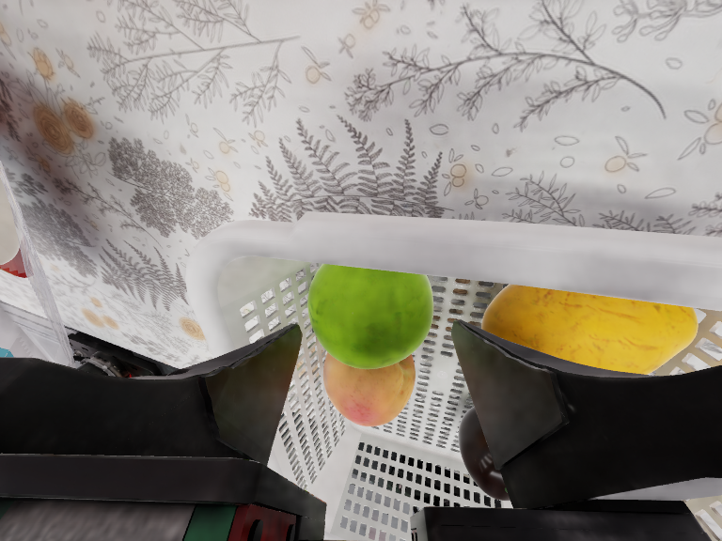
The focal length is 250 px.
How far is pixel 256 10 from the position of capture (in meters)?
0.14

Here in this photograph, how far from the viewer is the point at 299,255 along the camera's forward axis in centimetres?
8.4

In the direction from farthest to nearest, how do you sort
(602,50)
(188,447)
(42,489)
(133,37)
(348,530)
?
(348,530)
(133,37)
(602,50)
(188,447)
(42,489)

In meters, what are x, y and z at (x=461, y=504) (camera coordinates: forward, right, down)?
(0.265, 0.107, 0.251)

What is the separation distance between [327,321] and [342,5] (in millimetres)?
168

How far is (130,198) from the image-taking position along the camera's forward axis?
0.24 metres

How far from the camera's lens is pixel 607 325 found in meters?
0.11

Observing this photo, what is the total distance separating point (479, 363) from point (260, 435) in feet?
0.32

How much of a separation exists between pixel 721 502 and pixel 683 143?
6.70 inches

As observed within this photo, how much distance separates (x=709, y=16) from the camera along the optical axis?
0.10 m

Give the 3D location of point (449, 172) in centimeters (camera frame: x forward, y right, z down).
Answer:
(15.6, 5.6, -6.2)

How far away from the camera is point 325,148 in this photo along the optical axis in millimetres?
169

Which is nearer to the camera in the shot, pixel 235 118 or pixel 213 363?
pixel 213 363

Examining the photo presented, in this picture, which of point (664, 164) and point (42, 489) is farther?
point (664, 164)

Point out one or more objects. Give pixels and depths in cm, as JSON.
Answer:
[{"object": "white plastic basket", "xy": [437, 248], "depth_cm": 6.9}]

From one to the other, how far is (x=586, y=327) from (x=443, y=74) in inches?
5.74

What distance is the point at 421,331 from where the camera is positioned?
136 millimetres

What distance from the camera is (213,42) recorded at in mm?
156
